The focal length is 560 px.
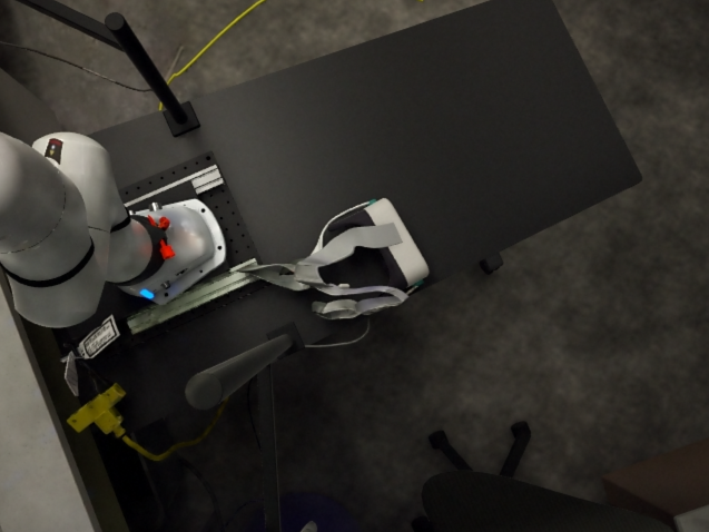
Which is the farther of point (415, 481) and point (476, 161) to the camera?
point (415, 481)

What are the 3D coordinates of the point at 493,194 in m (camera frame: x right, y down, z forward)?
(0.292, -0.151, 1.181)

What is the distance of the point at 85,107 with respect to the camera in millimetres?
2007

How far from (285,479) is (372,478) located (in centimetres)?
29.5

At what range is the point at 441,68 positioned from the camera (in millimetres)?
1205

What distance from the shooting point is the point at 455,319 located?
6.541 ft

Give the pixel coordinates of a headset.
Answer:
[386,244]

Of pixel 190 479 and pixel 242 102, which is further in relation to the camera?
pixel 190 479

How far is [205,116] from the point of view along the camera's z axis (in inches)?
45.93

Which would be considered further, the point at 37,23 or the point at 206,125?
the point at 37,23

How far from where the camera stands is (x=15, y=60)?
2012 mm

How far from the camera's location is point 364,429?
1.935 m

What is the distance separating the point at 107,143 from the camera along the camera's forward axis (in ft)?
3.773

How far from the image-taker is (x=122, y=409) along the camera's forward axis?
1.095 m

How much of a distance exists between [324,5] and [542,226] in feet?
4.518

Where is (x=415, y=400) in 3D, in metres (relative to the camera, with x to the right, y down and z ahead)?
(0.213, 0.467, 1.955)

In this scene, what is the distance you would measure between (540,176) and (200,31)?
145.6cm

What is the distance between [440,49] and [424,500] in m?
1.104
